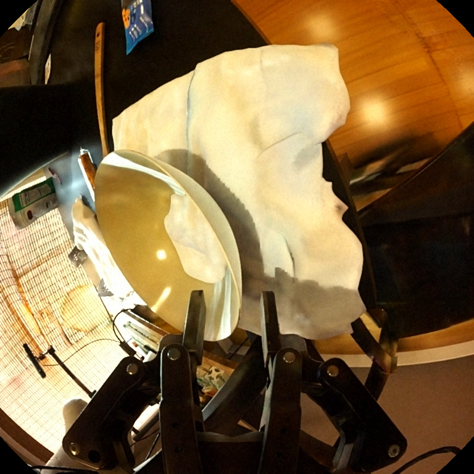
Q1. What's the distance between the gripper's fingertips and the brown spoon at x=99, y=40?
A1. Approx. 36.3 centimeters.

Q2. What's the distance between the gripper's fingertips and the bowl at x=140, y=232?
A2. Approx. 13.7 centimeters.

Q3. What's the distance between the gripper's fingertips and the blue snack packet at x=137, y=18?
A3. Approx. 27.6 centimeters.

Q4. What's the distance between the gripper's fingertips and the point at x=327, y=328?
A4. Approx. 9.3 centimeters.

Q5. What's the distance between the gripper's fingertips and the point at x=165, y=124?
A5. Approx. 14.9 centimeters.

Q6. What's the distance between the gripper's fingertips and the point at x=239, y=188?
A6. Approx. 6.7 centimeters.

